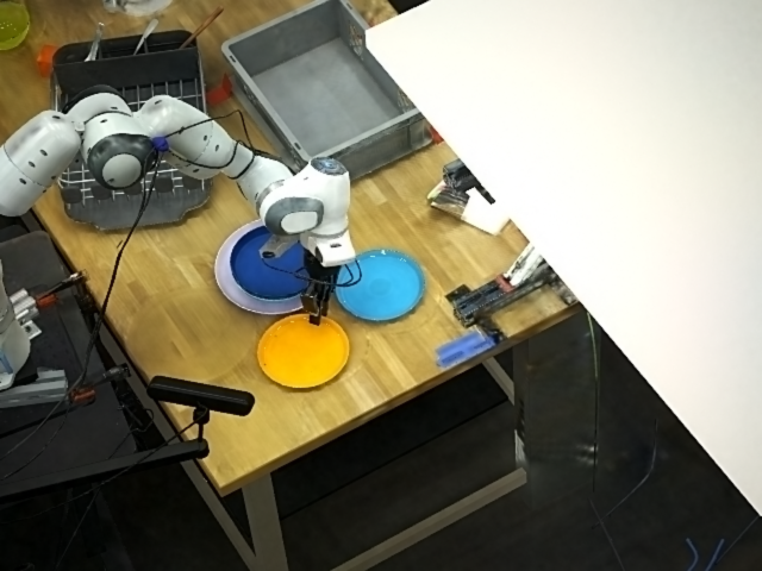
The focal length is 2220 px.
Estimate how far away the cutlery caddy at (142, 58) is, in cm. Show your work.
Real span ~ 30.0 cm
Edge pixels: (54, 70), (198, 52)
Apparent span = sqrt((198 - 54)**2 + (70 - 52)**2) = 145 px
Depth = focal length * real span / apparent span = 2220 * 30.0 / 145 = 459.3 cm
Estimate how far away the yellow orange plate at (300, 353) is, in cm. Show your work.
Real span ~ 17.8 cm
Edge pixels: (257, 350), (348, 350)
Apparent span = 348 - 257 = 91 px
Depth = focal length * real span / apparent span = 2220 * 17.8 / 91 = 434.2 cm
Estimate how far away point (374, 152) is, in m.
4.534
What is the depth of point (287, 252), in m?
4.417
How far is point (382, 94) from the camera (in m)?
4.686
